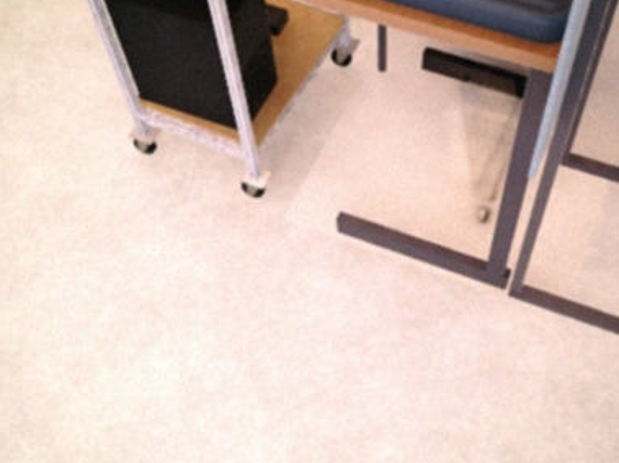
The distance from the camera to the spot at pixel <495, 88> is 1.97 m.
Seen from the camera, the spot at pixel <154, 4> lies at a depth of 1.53 m.
Looking through the camera, the spot at pixel <304, 82> is about 1.82 m away.
